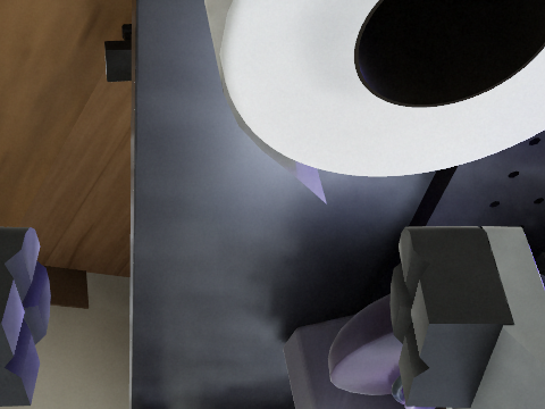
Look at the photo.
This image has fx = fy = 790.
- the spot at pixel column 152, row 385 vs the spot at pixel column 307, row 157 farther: The spot at pixel column 152, row 385.
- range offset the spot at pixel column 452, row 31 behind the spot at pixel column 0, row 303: 11.7 cm.
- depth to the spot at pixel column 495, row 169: 39.3 cm.
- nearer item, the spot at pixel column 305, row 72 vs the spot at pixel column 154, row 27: The spot at pixel column 305, row 72.
